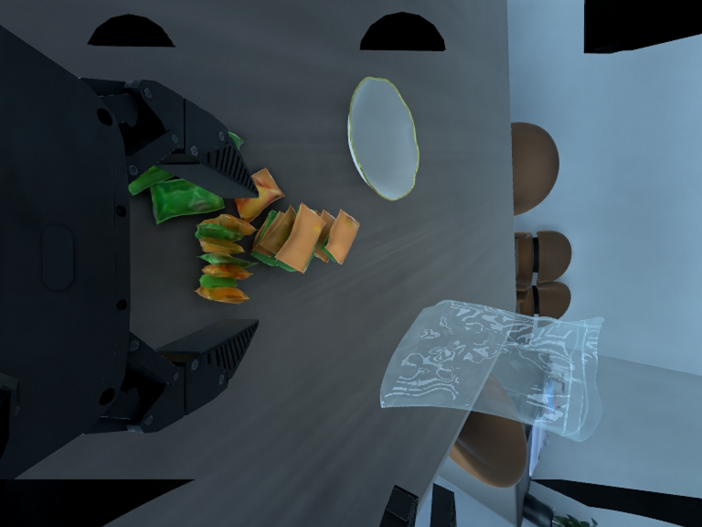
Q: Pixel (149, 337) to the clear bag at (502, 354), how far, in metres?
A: about 0.36 meters
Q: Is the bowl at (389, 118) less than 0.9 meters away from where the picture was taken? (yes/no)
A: yes
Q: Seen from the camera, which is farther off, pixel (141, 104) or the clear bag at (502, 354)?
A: the clear bag at (502, 354)
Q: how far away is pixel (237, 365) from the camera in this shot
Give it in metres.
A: about 0.15 meters
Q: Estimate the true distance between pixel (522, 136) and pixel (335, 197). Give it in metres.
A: about 1.50 meters
